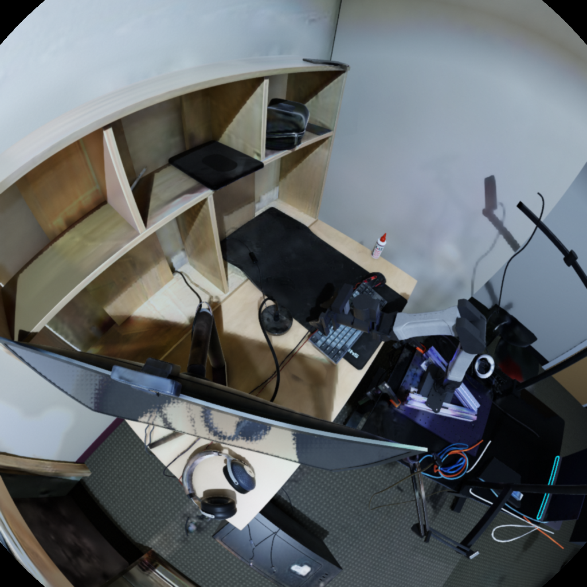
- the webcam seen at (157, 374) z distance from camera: 30.0 centimeters
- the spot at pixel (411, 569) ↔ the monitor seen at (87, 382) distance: 201.7 centimeters
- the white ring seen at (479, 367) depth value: 90.8 centimeters
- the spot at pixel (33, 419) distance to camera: 64.6 centimeters
